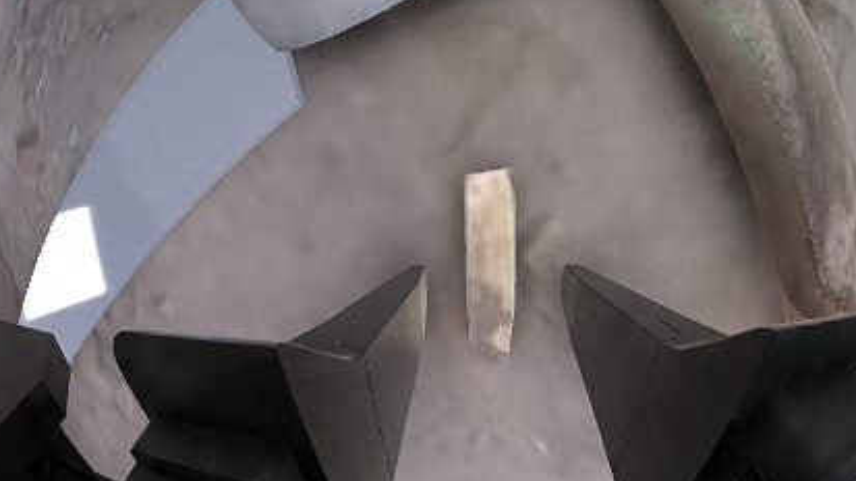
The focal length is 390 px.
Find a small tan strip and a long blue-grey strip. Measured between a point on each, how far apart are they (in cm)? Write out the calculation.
Small tan strip: at (488, 187), depth ≈ 10.2 cm
Long blue-grey strip: at (170, 119), depth ≈ 9.3 cm
Difference across the image ≈ 10.0 cm
Depth difference = 10.2 − 9.3 = 0.9 cm
Straight-line distance = √(difference across the image² + depth difference²) = √(10.0² + 0.9²) = 10.0 cm
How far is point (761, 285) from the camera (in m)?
0.12
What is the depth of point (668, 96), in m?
0.10
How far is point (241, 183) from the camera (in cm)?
10.5
